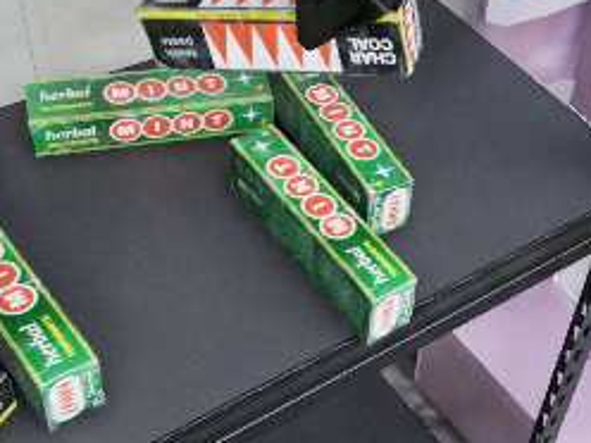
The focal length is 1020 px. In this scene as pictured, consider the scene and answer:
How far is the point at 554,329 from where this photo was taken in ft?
4.510

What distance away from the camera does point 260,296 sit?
2.378 ft

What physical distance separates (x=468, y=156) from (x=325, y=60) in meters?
0.218

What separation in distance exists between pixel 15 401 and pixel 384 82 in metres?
0.425

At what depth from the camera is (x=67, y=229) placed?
76.3 centimetres

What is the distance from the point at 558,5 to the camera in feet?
3.439

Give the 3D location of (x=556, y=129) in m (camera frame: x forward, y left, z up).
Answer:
(0.865, -0.227, 0.080)

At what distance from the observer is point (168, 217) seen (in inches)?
30.52

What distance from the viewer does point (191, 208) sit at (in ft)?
2.569

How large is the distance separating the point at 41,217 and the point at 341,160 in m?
0.223

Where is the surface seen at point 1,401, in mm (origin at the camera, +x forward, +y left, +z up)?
(637, 176, -109)

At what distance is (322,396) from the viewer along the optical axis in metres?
0.728

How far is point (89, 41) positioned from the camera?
882mm
